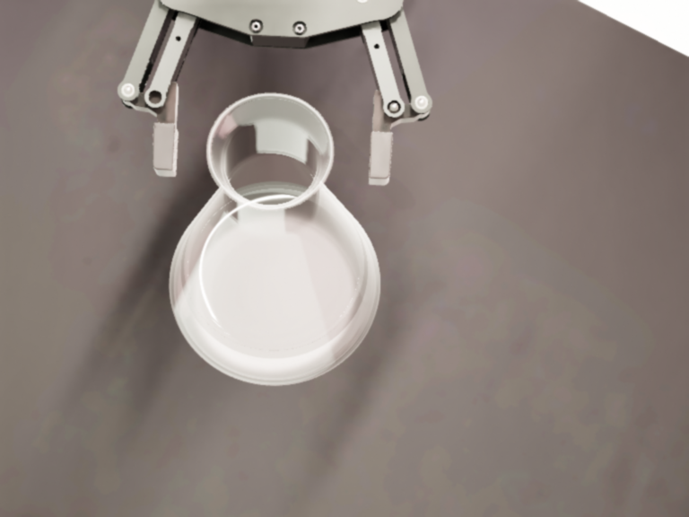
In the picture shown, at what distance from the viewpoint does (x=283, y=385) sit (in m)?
1.034

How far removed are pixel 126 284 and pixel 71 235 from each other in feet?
0.103

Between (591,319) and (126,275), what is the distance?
0.192m

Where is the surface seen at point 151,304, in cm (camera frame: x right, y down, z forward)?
(-7.9, 1.9, 104.6)

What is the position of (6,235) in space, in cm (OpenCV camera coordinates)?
(-14.0, -0.9, 105.6)

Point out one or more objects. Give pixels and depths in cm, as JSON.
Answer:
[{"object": "erlenmeyer flask", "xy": [305, 279], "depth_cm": 96.8}]

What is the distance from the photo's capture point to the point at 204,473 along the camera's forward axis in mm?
1021

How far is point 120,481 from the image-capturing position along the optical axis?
40.13 inches

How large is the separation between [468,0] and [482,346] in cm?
15.6

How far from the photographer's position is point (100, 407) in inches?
40.55

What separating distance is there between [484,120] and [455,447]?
144 mm

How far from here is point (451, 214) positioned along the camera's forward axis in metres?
1.062

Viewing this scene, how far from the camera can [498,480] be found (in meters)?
1.022

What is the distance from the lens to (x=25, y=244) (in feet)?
3.459

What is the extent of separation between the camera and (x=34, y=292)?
1.047m
